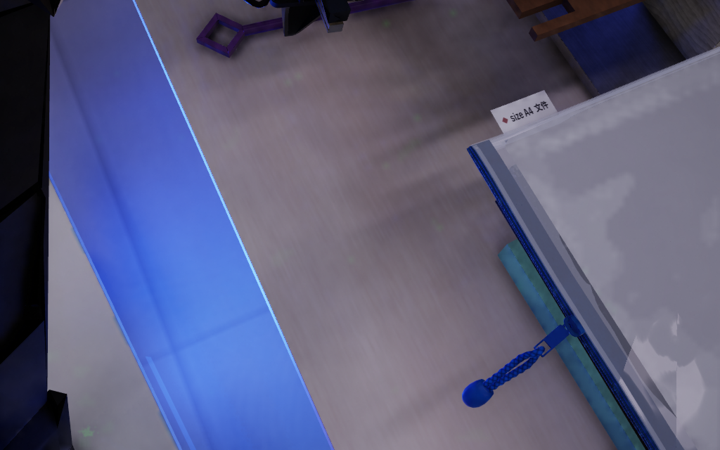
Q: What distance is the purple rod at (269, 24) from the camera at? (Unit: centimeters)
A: 52.7 centimetres
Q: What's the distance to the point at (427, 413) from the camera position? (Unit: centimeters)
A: 43.1 centimetres
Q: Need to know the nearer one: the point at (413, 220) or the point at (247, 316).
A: the point at (413, 220)
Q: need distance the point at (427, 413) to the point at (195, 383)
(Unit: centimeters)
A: 80.8 centimetres
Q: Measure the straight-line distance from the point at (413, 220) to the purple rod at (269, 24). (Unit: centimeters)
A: 19.3 centimetres
